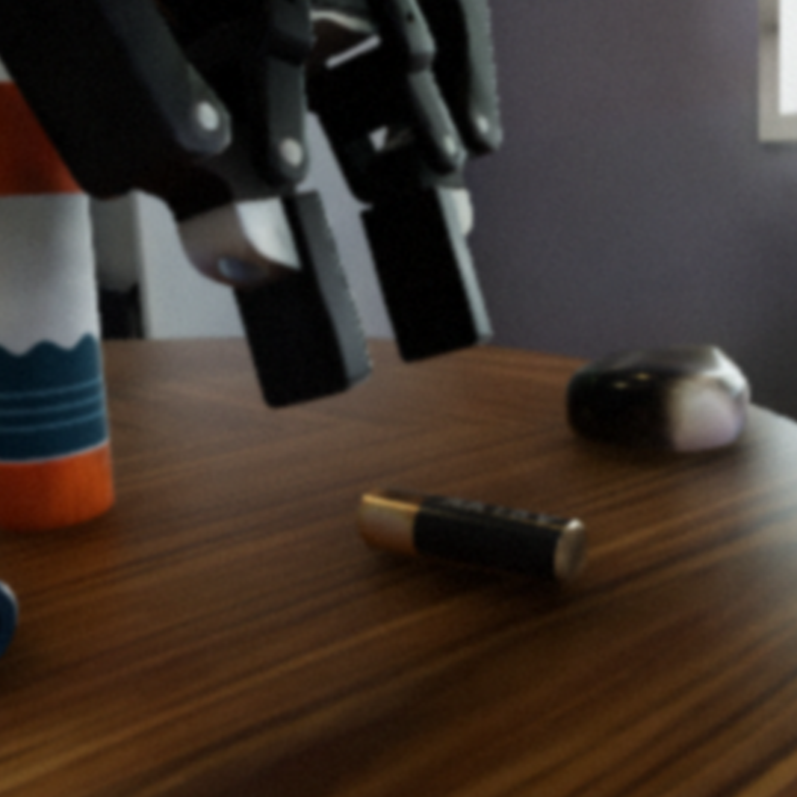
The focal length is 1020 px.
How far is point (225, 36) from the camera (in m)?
0.19
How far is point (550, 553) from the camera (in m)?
0.19
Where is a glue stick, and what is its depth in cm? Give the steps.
Pixel: (10, 326)
Edges: (22, 195), (52, 528)
Size in the image = sqrt((52 - 22)^2 + (528 - 195)^2) = 334 px
Actual size ≈ 7.8 cm
Distance from the camera = focal length * actual size / size in the image = 1020 * 7.8 / 334 = 23.8 cm
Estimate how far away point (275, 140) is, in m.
0.18
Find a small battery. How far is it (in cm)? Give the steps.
Pixel: (405, 521)
Edges: (357, 512), (586, 557)
Size in the image = sqrt((586 - 357)^2 + (557 - 512)^2) = 233 px
Actual size ≈ 4.9 cm
Distance from the camera = focal length * actual size / size in the image = 1020 * 4.9 / 233 = 21.5 cm
